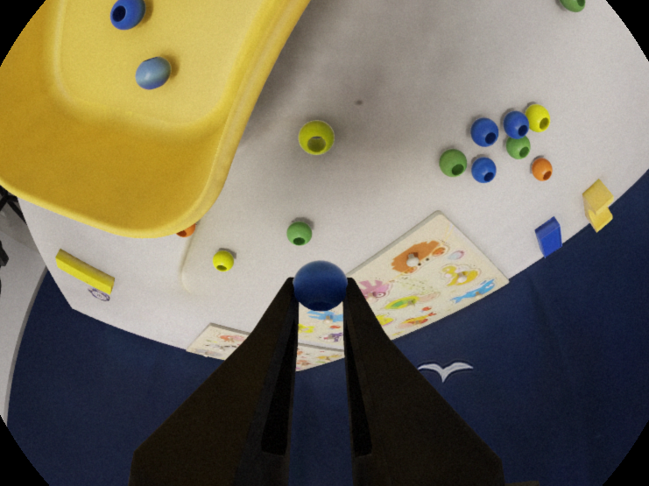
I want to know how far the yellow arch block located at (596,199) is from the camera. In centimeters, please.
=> 15.2 cm
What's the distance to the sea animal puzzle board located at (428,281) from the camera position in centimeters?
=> 26.5 cm
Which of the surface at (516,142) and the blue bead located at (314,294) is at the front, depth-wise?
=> the blue bead located at (314,294)
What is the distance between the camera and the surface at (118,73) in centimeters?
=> 8.5 cm
